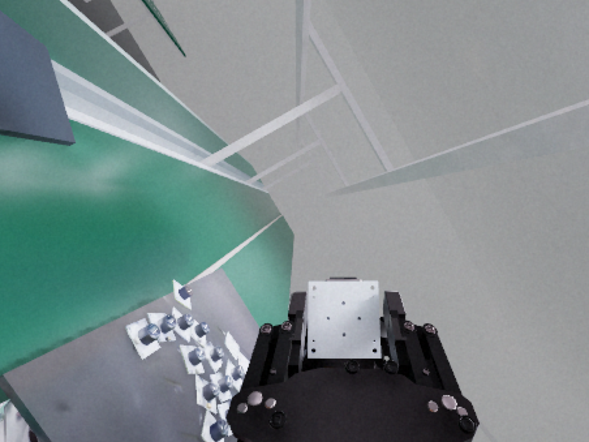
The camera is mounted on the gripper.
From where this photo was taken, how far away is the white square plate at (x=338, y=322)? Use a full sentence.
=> The white square plate at (x=338, y=322) has a depth from the camera of 17.7 centimetres.
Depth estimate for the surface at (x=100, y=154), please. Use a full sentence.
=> The estimated depth of the surface at (x=100, y=154) from the camera is 70.8 centimetres.
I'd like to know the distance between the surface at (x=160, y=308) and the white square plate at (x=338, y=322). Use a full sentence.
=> The distance separating the surface at (x=160, y=308) and the white square plate at (x=338, y=322) is roughly 37.3 centimetres.
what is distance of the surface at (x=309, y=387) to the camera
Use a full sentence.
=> The depth of the surface at (x=309, y=387) is 12.3 centimetres.
